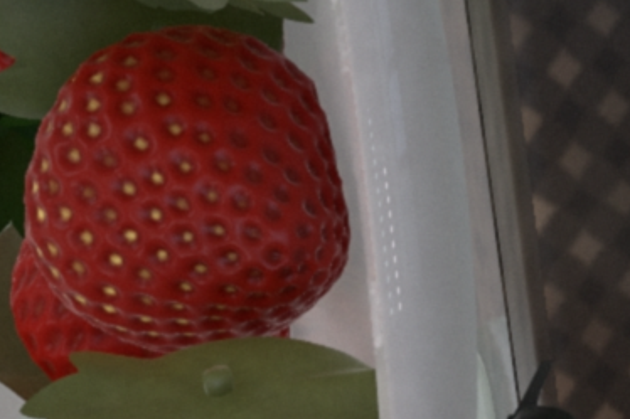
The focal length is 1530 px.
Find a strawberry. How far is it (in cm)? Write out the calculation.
Position in the image: (127, 199)
Edge pixels: (25, 214), (336, 161)
Span in the image = sqrt((336 - 25)**2 + (214 - 161)**2) = 315 px
Real span ~ 3.0 cm
Depth = focal length * real span / span in the image = 1530 * 3.0 / 315 = 14.6 cm
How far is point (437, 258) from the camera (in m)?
0.080
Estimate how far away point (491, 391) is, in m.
0.609
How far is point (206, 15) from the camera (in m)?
0.156
